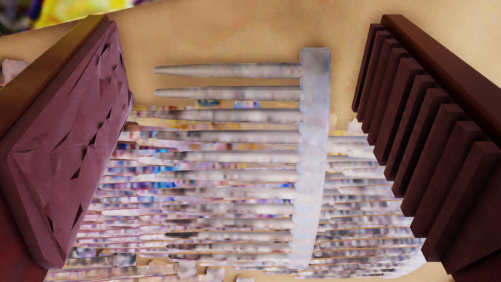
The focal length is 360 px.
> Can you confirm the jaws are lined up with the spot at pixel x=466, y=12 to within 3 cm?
no
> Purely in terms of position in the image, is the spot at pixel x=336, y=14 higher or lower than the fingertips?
higher
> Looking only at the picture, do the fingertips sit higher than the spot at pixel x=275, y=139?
yes
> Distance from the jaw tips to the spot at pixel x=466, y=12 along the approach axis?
approximately 0.9 cm
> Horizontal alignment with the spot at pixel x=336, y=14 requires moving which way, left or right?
right
